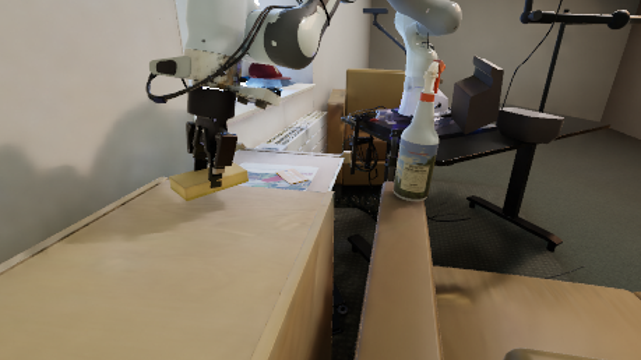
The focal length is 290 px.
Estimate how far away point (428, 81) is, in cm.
61.1
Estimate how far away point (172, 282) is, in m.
0.38
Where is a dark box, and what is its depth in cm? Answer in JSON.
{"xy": [465, 108], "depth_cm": 103.8}
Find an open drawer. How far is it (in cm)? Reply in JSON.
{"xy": [270, 156], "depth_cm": 91.3}
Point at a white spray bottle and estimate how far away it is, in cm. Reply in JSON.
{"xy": [421, 172], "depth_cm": 64.9}
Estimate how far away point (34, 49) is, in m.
0.48
